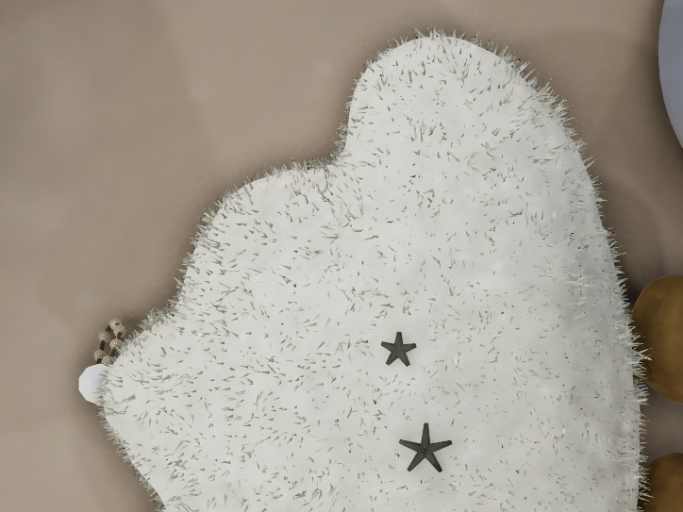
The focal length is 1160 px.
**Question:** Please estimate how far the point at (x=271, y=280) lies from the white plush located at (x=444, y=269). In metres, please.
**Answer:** 0.024 metres.

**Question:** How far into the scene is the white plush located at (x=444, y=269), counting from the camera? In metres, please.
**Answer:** 0.152 metres.

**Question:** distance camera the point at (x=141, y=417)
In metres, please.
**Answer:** 0.165 metres.

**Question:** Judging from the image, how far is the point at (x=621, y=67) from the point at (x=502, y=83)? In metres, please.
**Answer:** 0.035 metres.

